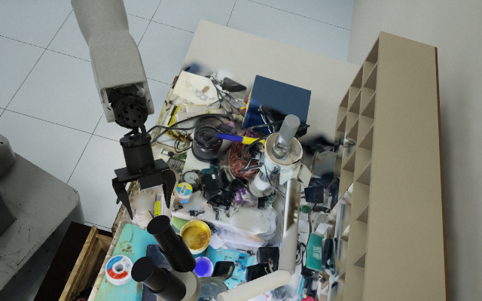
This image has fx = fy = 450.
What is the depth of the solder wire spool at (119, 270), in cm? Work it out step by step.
Real span: about 6.2 cm
Opposite edges: (119, 255), (119, 285)
Span in the image = 285 - 255 = 30 px
Depth = focal length * real span / span in the image = 450 * 6.2 / 30 = 93.0 cm
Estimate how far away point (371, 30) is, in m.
2.201
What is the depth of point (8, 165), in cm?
157.7
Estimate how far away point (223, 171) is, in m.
1.093
